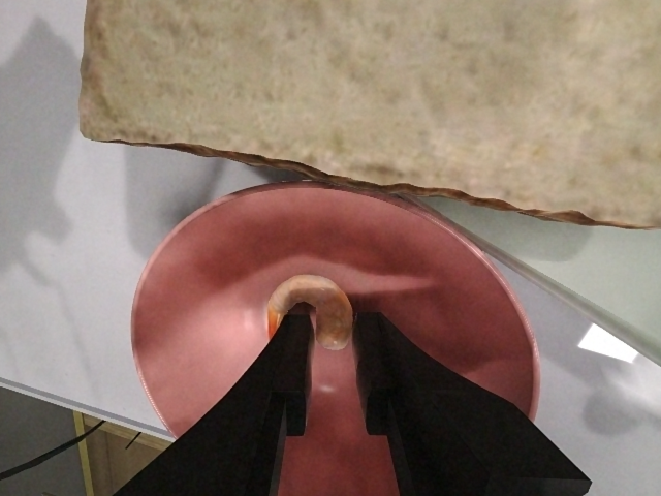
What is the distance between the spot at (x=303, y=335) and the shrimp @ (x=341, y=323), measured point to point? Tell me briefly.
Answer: Somewhere around 0.7 inches.
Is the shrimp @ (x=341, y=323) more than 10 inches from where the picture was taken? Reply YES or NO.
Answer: NO
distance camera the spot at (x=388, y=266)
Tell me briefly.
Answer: Approximately 4.4 inches.
